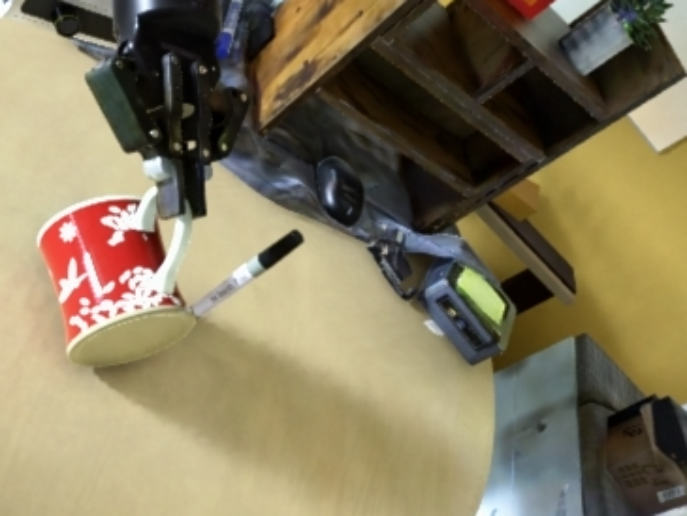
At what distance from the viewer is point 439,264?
1054 mm

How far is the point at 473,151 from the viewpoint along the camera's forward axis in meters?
1.093

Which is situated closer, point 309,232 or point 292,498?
point 292,498

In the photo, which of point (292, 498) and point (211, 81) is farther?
point (292, 498)

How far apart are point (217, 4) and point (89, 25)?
0.115 m

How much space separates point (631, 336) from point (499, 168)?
132.7 cm

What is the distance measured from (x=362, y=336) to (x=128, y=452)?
1.203 feet

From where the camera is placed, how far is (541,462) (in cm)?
166.3

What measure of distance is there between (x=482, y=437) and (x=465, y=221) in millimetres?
1211

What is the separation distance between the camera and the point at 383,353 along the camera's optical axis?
887mm

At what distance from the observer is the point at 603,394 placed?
176.3 centimetres

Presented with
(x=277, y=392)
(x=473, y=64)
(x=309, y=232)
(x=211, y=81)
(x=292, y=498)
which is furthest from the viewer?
(x=473, y=64)

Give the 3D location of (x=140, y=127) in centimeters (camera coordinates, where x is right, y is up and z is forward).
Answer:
(-12.9, 8.3, 49.6)

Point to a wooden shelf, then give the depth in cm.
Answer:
(362, 38), 84.1 cm

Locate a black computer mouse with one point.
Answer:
[335, 179]

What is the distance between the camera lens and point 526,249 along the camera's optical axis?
188.9 cm

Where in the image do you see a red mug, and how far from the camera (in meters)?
(115, 249), 0.529 meters

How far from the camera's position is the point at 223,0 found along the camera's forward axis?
992 mm

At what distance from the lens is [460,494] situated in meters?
0.859

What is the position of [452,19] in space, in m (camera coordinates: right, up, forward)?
(0.125, 0.285, 1.015)
